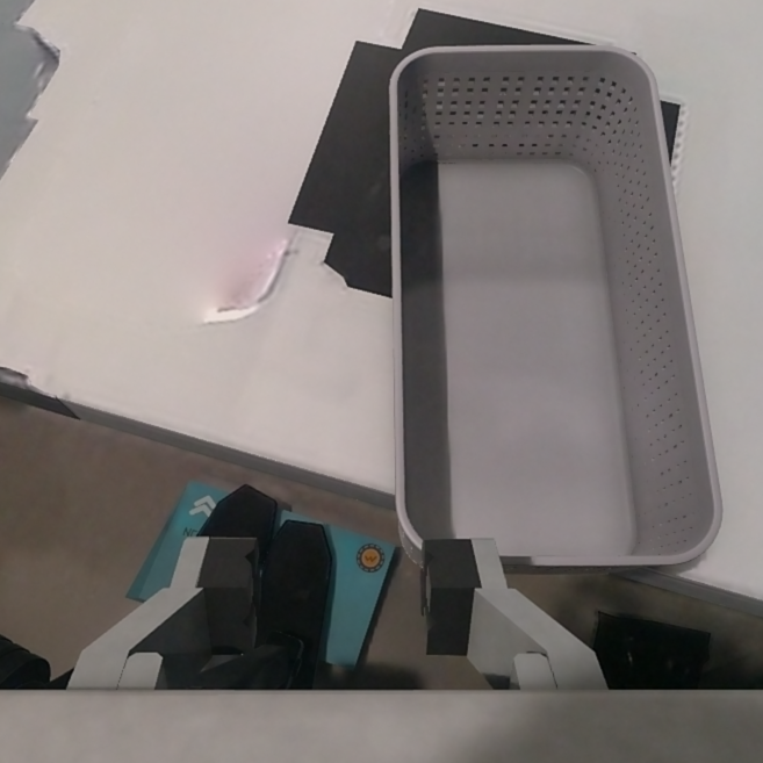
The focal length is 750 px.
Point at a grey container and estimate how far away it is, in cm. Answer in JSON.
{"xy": [491, 405], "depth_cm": 26.4}
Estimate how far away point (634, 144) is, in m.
0.254
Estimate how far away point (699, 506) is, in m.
0.205
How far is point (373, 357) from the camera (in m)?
0.273
